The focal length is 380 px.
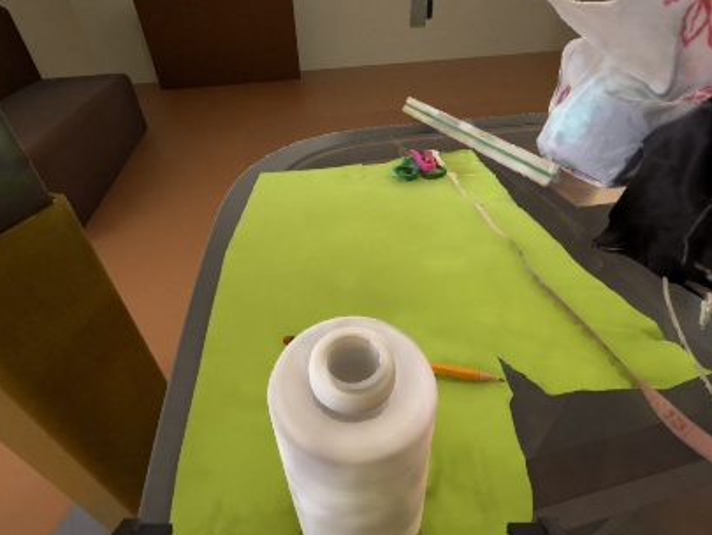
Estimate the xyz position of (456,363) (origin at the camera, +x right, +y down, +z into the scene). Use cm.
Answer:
(6.5, 6.3, 24.8)

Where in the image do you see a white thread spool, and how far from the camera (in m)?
[377,437], 0.097 m

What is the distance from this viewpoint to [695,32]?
14.85 inches

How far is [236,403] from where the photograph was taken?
0.23 meters

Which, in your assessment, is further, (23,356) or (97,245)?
(97,245)

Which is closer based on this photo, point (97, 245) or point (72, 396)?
point (72, 396)

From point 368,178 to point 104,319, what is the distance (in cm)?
37.5

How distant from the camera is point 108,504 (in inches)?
22.71

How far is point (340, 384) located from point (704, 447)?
22.5 cm

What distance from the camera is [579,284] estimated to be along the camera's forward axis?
0.30 metres

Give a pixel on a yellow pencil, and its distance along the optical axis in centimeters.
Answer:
(456,372), 23.5 centimeters

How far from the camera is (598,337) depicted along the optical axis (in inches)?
9.86

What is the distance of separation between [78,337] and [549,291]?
1.638 ft

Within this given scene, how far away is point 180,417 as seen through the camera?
0.730ft

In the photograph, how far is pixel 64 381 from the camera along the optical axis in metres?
0.42

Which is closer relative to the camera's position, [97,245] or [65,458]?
[65,458]

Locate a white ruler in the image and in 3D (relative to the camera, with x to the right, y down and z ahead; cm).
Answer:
(489, 145), at (18.1, -16.6, 51.6)

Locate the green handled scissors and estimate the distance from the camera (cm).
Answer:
(408,168), 46.9 cm

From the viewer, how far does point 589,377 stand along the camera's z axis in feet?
0.77

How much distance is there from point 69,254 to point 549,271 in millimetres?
488

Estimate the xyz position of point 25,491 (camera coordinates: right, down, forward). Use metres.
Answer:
(-0.769, 0.521, 0.861)
